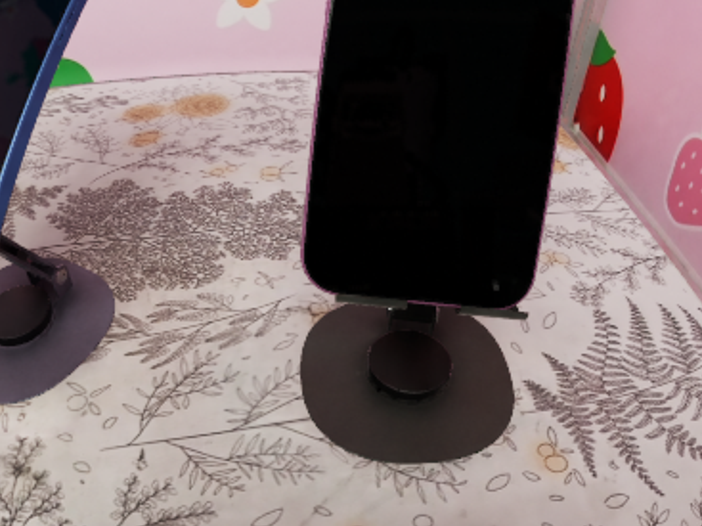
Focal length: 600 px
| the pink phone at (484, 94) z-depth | 0.165 m. |
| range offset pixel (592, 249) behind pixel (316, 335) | 0.062 m. |
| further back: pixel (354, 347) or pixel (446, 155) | Pixel (354, 347). |
